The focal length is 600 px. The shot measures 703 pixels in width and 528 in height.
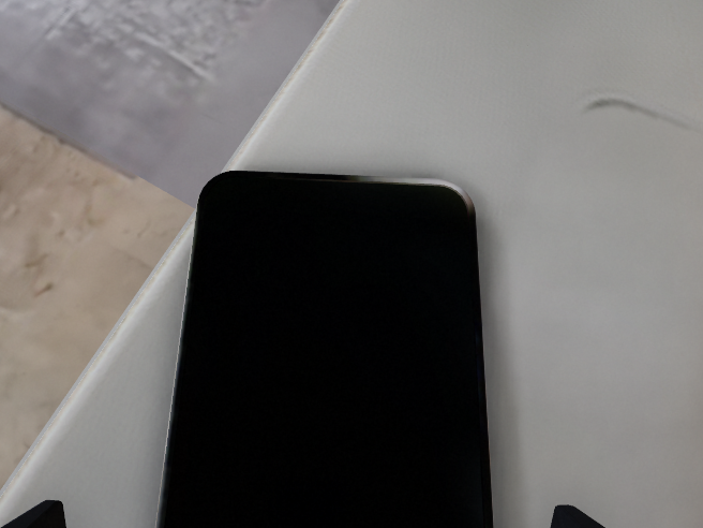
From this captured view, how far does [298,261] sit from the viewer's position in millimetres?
161

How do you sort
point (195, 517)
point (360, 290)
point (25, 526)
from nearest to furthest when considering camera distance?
point (25, 526) → point (195, 517) → point (360, 290)

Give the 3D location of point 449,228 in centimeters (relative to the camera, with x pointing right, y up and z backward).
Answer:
(2.7, 1.0, -16.8)

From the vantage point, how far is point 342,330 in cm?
15.5

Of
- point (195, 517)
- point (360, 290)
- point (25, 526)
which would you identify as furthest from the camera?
point (360, 290)

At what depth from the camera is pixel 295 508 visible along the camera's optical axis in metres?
0.140

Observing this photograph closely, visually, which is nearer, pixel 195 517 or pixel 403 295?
pixel 195 517

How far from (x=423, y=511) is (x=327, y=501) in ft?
0.074

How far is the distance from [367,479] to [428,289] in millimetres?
51

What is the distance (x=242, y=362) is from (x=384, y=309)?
3.9 centimetres

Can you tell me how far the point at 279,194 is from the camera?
0.551 ft

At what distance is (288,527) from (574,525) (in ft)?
0.218

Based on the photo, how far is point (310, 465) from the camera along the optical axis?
0.143 metres

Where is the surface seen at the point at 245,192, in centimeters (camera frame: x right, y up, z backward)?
(-3.0, 2.0, -16.8)

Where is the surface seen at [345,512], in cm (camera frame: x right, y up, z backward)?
(-0.1, -5.8, -14.0)

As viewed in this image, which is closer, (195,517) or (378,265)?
(195,517)

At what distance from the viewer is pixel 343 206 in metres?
0.168

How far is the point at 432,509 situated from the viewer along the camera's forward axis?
5.57 inches

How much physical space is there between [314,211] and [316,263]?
0.051 feet

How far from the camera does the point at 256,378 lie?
0.149 m

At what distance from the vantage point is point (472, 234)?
0.167m
